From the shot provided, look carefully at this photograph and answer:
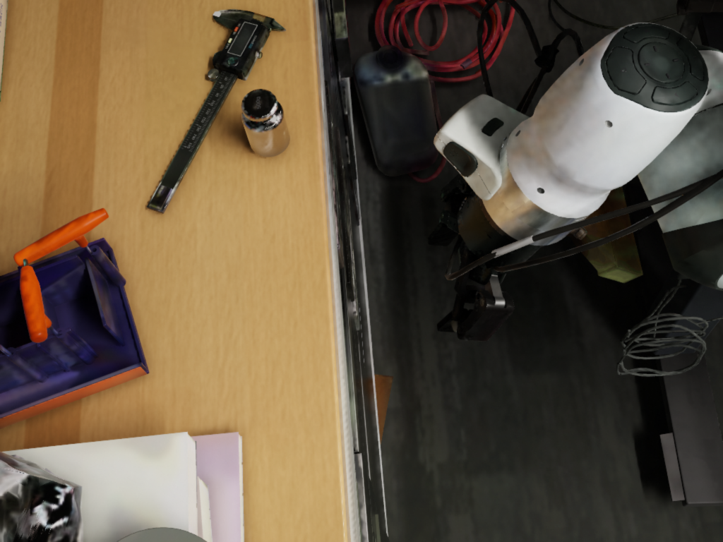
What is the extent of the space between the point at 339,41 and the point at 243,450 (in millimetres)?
668

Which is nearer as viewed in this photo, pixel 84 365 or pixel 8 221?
pixel 84 365

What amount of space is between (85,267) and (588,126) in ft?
1.37

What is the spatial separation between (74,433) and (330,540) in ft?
0.75

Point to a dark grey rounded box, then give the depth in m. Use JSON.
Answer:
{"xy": [405, 94], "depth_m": 1.902}

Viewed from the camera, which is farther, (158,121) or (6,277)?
(158,121)

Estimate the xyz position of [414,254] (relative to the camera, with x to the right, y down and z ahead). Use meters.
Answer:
(0.107, -0.033, 1.829)

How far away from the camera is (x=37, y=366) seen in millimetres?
739

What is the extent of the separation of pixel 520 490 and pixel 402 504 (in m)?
0.21

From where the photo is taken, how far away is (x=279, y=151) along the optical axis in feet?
2.73

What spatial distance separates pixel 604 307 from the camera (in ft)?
5.75

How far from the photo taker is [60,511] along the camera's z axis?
61.8cm

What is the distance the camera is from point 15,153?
86.2 cm

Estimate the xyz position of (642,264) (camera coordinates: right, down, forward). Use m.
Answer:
(0.522, -0.012, 1.691)

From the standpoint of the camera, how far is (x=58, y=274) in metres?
0.74

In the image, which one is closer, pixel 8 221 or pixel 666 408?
pixel 8 221

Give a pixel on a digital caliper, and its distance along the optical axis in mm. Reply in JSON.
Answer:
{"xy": [231, 61], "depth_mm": 870}

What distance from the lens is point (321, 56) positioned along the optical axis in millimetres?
957

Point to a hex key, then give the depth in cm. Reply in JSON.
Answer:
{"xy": [62, 237], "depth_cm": 68.9}

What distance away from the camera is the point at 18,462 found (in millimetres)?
636
